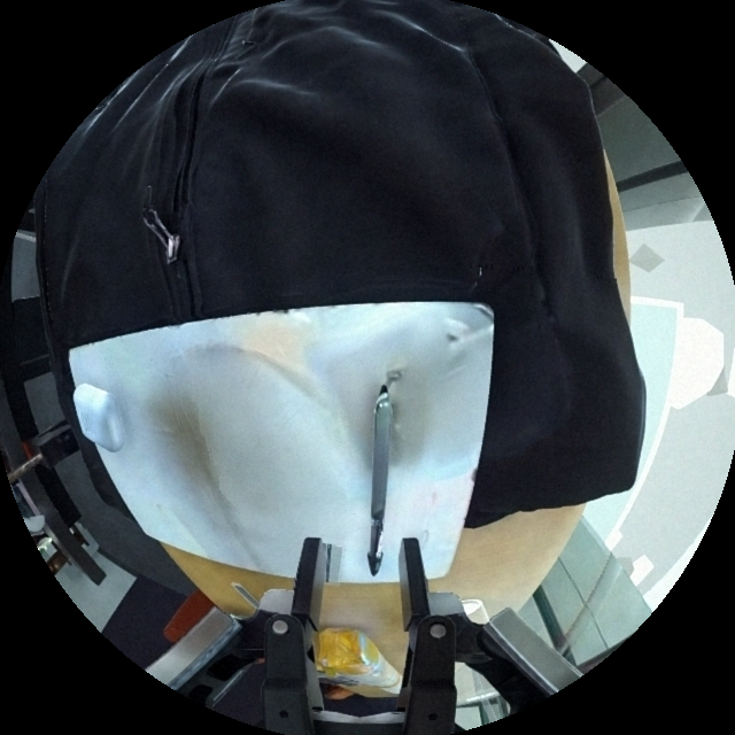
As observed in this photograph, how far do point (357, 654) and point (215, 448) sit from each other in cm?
31.2

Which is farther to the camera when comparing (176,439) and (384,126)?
(176,439)

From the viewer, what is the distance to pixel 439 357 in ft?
0.34

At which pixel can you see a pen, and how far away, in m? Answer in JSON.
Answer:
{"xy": [377, 528], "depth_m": 0.123}

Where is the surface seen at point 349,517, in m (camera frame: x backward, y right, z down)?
(-0.130, -0.010, 0.085)

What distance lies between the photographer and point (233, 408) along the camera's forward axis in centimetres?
11.3

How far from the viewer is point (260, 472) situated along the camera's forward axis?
123 millimetres

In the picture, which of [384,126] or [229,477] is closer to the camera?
[384,126]

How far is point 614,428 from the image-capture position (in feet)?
0.27

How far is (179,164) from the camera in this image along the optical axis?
84mm

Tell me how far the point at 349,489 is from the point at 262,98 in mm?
203

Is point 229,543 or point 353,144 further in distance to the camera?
point 229,543

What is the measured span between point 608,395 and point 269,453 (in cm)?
16.7

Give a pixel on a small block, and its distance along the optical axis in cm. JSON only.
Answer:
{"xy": [87, 399], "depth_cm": 9.7}

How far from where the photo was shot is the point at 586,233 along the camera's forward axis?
81 millimetres

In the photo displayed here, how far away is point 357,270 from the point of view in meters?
0.10

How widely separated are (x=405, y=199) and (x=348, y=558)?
0.674ft

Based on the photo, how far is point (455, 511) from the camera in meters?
0.13

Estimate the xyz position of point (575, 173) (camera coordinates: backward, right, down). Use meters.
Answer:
(-0.067, 0.096, -0.089)
